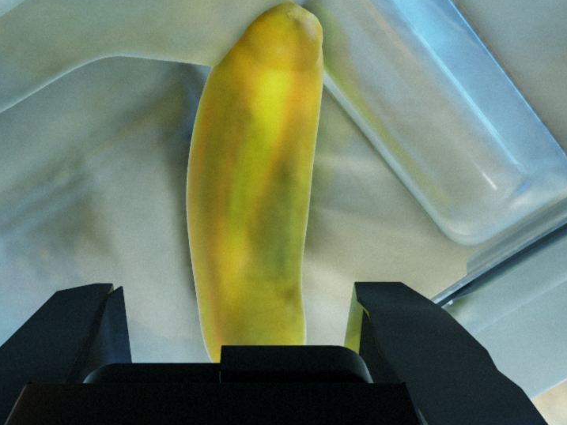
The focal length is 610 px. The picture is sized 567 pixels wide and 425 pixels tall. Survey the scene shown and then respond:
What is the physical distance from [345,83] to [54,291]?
87 millimetres

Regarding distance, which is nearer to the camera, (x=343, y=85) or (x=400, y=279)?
(x=343, y=85)

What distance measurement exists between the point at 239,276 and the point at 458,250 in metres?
0.056

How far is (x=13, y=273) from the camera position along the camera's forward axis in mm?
147

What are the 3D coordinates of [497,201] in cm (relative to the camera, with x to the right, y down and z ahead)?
(4.3, -0.2, 12.5)

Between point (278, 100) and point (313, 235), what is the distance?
5.0 cm

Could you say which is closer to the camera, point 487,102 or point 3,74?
point 3,74

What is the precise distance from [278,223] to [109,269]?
51 millimetres

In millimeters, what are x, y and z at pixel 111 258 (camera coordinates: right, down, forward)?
(-45, 12, 156)

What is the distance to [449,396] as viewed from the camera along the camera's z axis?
8.2 cm

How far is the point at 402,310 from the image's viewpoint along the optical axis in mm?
104

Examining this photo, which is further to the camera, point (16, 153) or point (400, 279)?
point (400, 279)

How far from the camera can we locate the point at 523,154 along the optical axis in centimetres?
12.6

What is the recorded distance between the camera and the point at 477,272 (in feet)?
0.502

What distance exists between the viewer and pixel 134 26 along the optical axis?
86 mm

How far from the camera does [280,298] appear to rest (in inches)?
5.30

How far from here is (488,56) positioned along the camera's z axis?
0.137 m
